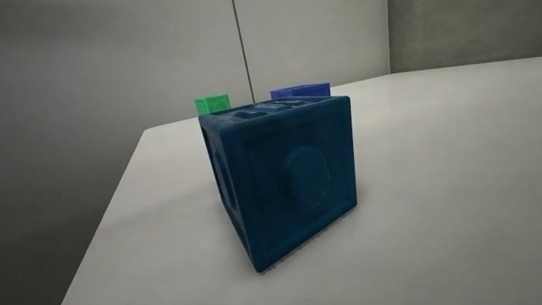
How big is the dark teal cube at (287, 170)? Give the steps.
True span: about 6.4 cm
Edge pixels: (272, 99), (303, 243)
Span in the image = sqrt((303 - 272)^2 + (243 - 99)^2) = 147 px
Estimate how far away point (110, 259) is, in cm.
8.4
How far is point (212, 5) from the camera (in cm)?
52.9
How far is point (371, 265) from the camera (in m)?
0.06
